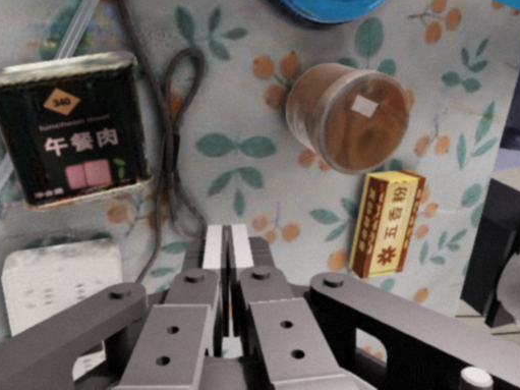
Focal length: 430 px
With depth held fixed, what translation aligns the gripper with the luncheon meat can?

10.3 cm to the left, then 3.0 cm up

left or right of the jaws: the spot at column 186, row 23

Left

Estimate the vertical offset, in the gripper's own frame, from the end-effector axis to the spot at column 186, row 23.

9.6 cm up

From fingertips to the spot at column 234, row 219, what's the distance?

Approx. 26.6 cm

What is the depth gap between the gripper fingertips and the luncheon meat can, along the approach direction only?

Approx. 14.2 cm

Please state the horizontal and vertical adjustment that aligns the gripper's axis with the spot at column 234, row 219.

0.9 cm to the right, then 8.0 cm down

